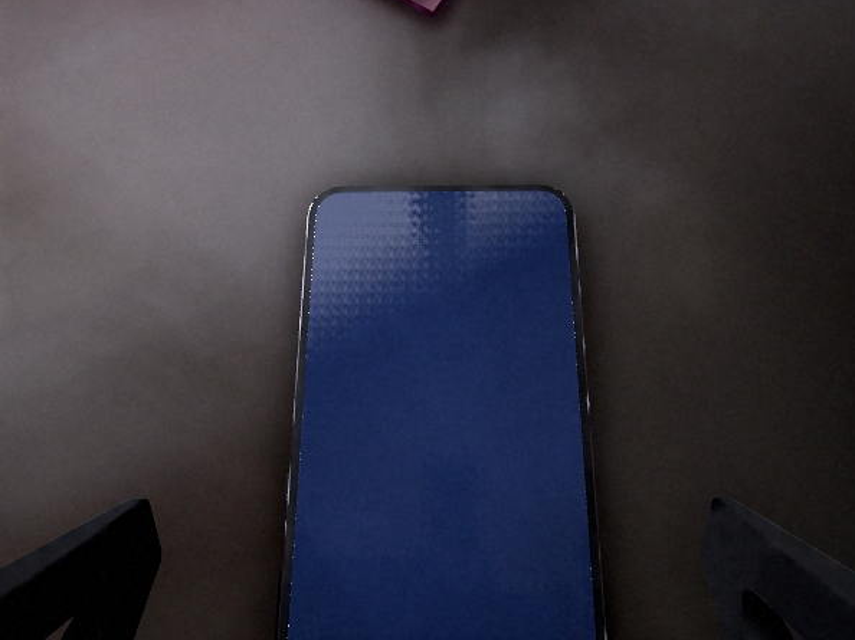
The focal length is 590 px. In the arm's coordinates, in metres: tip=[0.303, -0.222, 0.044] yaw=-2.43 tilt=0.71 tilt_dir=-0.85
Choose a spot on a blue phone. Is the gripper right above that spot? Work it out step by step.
Blue phone: at (409, 426)
Going straight down, the gripper lands at: (438, 513)
Error right in the picture ≈ -0.007 m
Error up in the picture ≈ 0.021 m
Picture right, in the arm's axes = (cos(yaw), sin(yaw)) = (cos(-2.43), sin(-2.43)) = (-0.757, -0.653)
Picture up, in the arm's axes = (-sin(yaw), cos(yaw)) = (0.653, -0.757)
Move = error right · picture right + error up · picture up = -0.007 · (-0.757, -0.653) + 0.021 · (0.653, -0.757) = (0.019, -0.011) m
Target = tip + move = (0.303, -0.222) + (0.019, -0.011) = (0.322, -0.233) m
Distance to move = √(0.019² + (-0.011)²) = 0.022 m
Lined up (within 0.02 m)? 0.022 ≥ 0.02, so no
